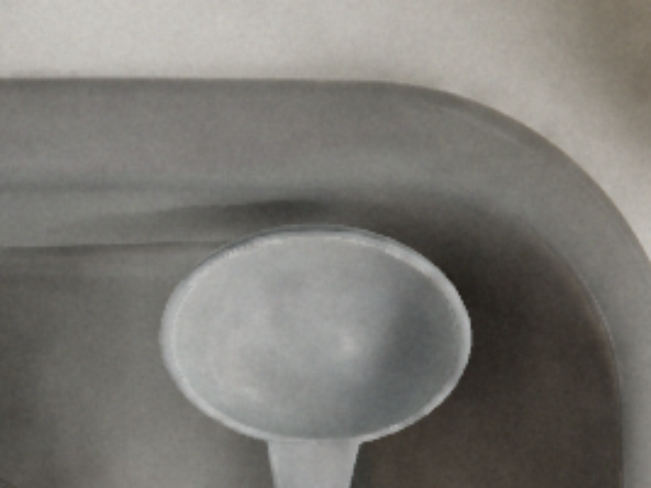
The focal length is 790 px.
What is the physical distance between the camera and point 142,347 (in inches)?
6.00

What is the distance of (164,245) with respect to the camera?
0.151m

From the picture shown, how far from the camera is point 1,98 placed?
3.33 inches

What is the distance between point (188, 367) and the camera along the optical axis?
0.108 metres

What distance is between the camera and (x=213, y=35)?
0.315ft

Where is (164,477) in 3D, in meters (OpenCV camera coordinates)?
(-0.032, 0.047, 0.151)

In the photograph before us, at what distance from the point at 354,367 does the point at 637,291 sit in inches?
1.66

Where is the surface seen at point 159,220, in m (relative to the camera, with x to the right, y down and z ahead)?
(-0.025, -0.003, 0.118)

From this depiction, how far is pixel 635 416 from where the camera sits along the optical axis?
0.098 metres

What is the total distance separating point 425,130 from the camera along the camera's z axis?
9.5 centimetres

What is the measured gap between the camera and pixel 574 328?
10.3 cm

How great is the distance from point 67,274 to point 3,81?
0.231ft

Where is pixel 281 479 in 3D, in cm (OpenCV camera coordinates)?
(-0.6, 3.4, 10.9)

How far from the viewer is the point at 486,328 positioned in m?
0.123
